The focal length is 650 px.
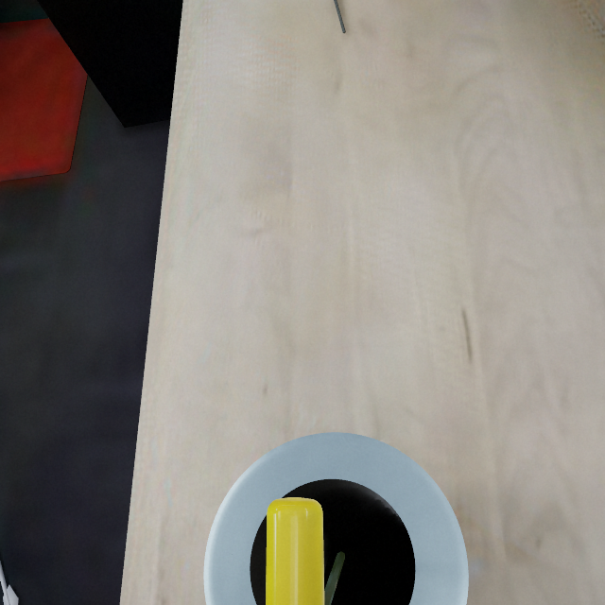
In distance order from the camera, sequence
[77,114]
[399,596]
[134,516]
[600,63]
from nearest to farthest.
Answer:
1. [399,596]
2. [134,516]
3. [600,63]
4. [77,114]

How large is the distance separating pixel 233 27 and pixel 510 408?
1.393ft

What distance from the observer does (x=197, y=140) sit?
1.830 feet

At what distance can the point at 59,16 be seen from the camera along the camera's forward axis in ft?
4.840

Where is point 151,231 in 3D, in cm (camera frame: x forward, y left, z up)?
(163.8, 37.8, 17.9)

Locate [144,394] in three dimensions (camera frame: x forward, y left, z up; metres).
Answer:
(0.467, 0.113, -0.066)

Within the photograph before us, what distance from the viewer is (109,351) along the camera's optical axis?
151.7cm

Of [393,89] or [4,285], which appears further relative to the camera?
[4,285]

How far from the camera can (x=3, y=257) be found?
5.602ft

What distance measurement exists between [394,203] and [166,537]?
282 mm

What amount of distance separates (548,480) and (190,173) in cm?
35.7

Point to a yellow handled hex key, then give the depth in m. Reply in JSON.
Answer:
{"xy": [289, 572], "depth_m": 0.136}

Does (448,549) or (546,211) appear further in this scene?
(546,211)

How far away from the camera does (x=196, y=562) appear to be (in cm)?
40.9

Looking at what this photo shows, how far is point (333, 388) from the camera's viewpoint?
0.438 metres

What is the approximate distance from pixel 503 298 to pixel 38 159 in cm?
168.9

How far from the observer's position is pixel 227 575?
0.252 m

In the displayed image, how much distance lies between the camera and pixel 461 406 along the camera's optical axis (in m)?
0.415
